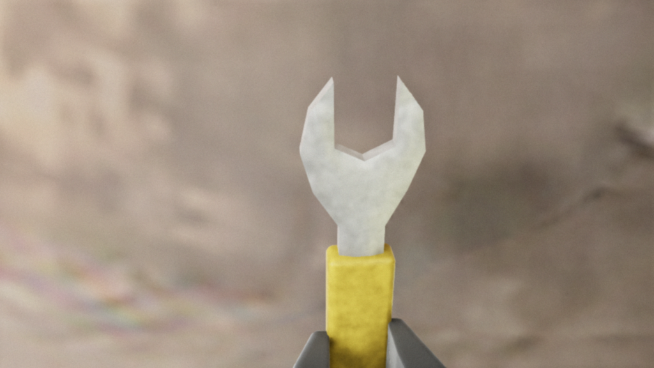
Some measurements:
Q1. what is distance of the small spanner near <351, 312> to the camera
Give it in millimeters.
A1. 108mm

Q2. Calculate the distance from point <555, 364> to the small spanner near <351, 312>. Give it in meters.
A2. 0.125m

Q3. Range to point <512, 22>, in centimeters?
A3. 14.9cm

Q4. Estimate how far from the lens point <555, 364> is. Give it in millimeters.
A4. 201mm

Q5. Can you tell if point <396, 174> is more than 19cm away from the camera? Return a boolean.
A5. False

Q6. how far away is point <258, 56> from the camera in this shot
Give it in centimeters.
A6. 15.3cm

